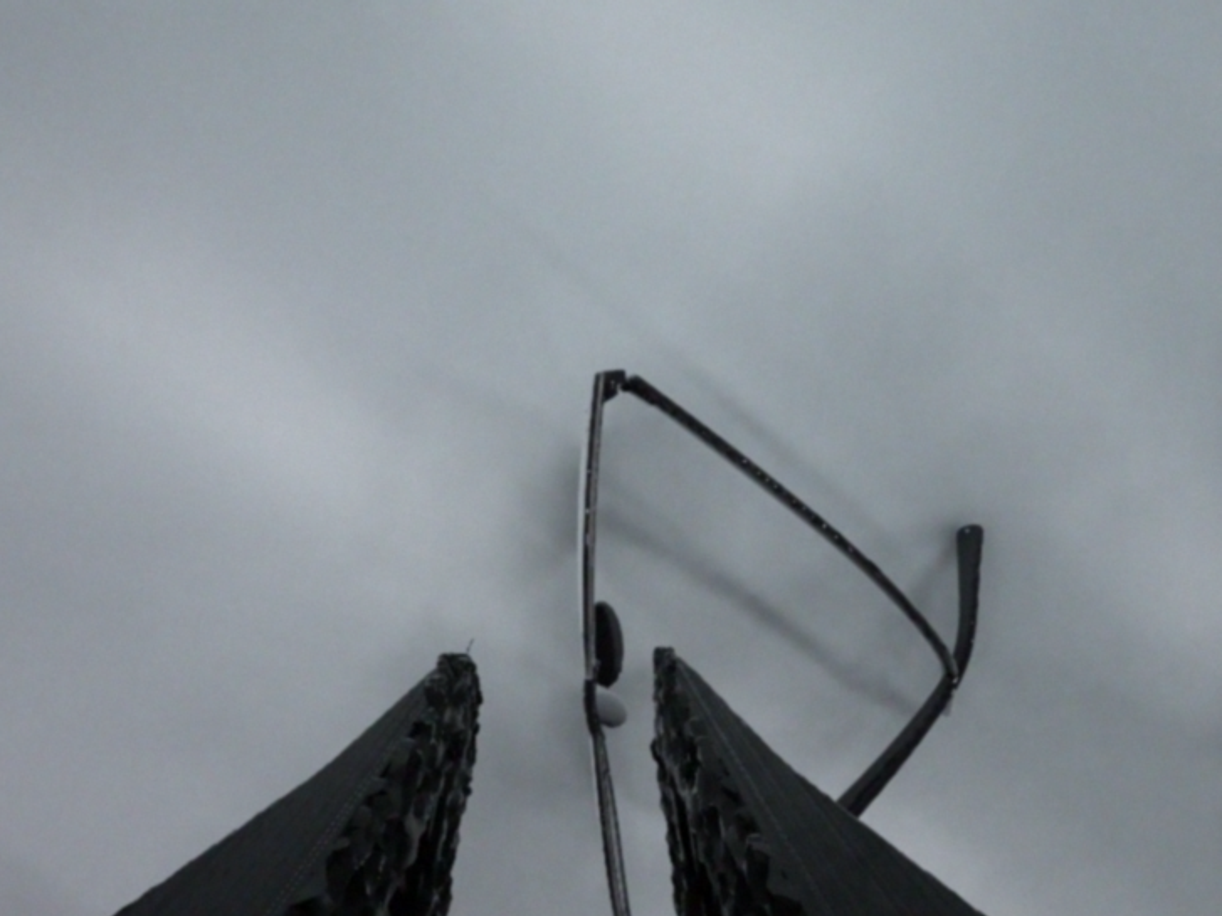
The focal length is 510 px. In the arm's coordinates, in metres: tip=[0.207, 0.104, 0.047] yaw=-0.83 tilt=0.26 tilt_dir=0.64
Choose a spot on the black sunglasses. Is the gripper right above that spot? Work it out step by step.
Black sunglasses: at (602, 647)
Where the gripper would land: (563, 564)
Gap right in the image ≈ 0.009 m
Gap up in the image ≈ -0.011 m
Image right, in the arm's axes = (cos(yaw), sin(yaw)) = (cos(-0.83), sin(-0.83)) = (0.675, -0.738)
Image up, in the arm's axes = (-sin(yaw), cos(yaw)) = (0.738, 0.675)
Move = gap right × image right + gap up × image up = 0.009 × (0.675, -0.738) + (-0.011) × (0.738, 0.675) = (-0.002, -0.014) m
New position = tip + move = (0.207, 0.104) + (-0.002, -0.014) = (0.205, 0.090) m
Distance to move = √((-0.002)² + (-0.014)²) = 0.014 m
Lined up (within 0.02 m)? 0.014 < 0.02, so yes
